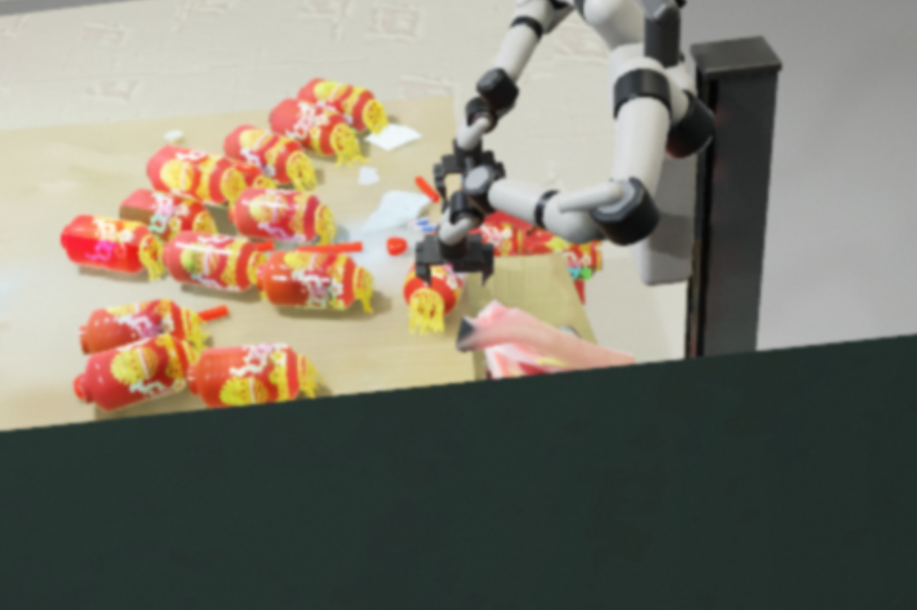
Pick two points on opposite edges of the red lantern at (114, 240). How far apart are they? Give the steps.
Real span ≈ 10.7 cm
Opposite edges: (108, 270), (120, 219)
Apparent span = √((120 - 108)² + (270 - 219)²) = 52 px
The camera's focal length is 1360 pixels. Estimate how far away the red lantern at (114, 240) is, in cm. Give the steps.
Depth = focal length × real span / apparent span = 1360 × 10.7 / 52 = 279.8 cm
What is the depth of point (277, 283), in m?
2.61
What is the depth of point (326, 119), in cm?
308.7
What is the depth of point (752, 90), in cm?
227.8
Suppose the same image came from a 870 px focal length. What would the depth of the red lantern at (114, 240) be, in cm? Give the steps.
Depth = focal length × real span / apparent span = 870 × 10.7 / 52 = 179.0 cm
